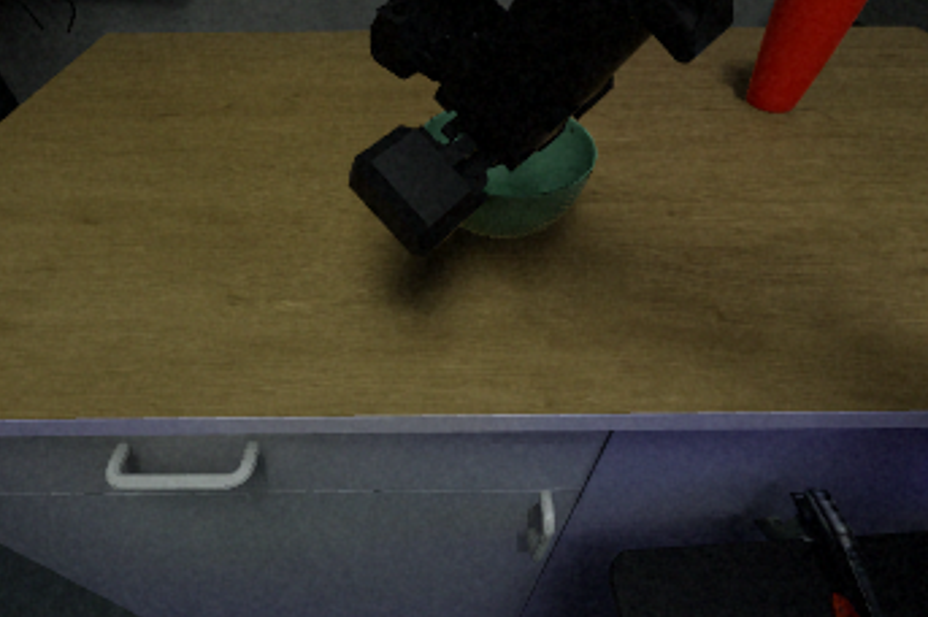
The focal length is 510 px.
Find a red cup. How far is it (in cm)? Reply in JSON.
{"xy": [823, 12], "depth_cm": 49.4}
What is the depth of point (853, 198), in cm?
47.0
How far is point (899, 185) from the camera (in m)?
0.48
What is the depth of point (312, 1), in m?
1.06
